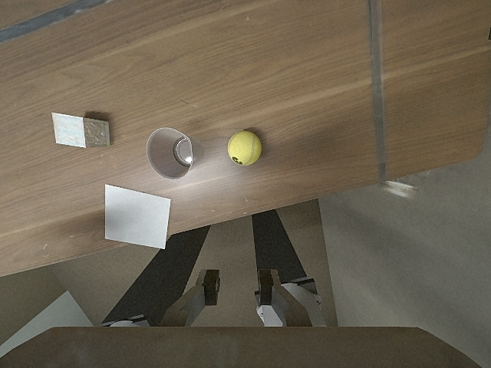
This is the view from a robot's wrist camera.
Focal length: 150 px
The estimated depth of the clear cup at <182, 152> from the camera is 334 mm.
To aim the arm at the clear cup at <182, 152>, jog it 131 mm to the left and 91 mm up.
Relative to the jaws, the side-to-side position of the white cube at <67, 129> is 313 mm to the left.
